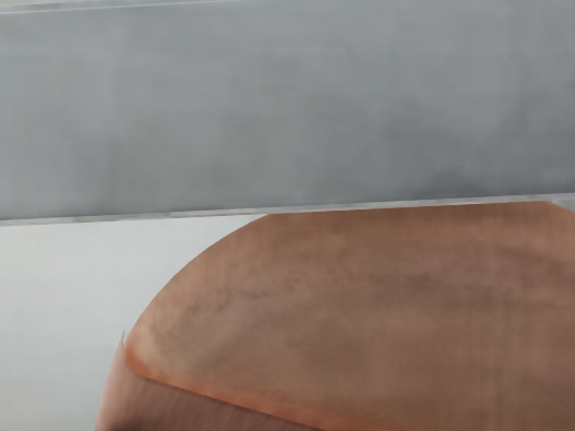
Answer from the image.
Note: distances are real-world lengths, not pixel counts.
**Question:** Can you estimate how far the point at column 549, row 363 is from the point at column 448, row 103?
**Answer:** 0.037 m

**Question:** Which one is closer up, the point at column 549, row 363 or the point at column 448, row 103?
**Answer:** the point at column 448, row 103

**Question:** Tell me if the point at column 411, row 35 is farther away than the point at column 330, row 380.
**Answer:** no

**Question:** For this photo, is the point at column 324, row 273 or the point at column 48, row 38 closer to the camera?
**Answer:** the point at column 48, row 38

**Question:** Quick check: how far is the point at column 330, row 380 from the point at column 324, row 273?
**Answer:** 0.011 m

**Question:** Distance of the point at column 534, row 83 from camera < 0.1 m?
**Answer:** yes

**Question:** Report the point-to-point distance between the point at column 48, row 38 and the point at column 534, row 83.
**Answer:** 0.027 m

